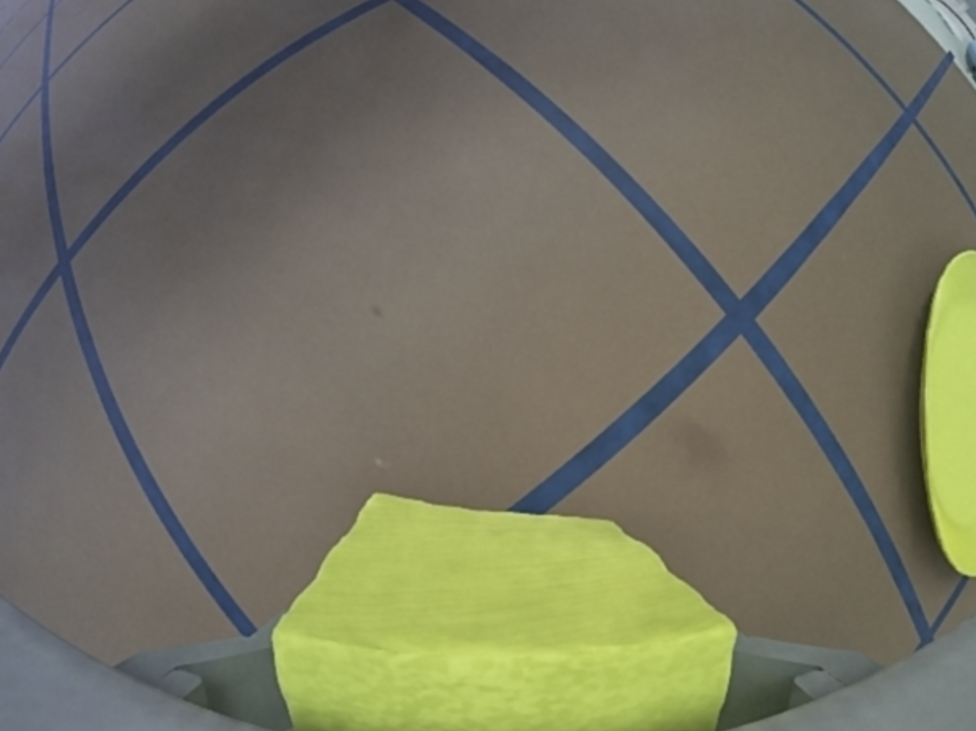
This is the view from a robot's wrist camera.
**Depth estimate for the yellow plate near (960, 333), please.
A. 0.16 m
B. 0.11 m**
A. 0.16 m

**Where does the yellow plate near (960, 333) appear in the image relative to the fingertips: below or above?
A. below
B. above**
B. above

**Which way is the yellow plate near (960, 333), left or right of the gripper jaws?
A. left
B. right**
B. right

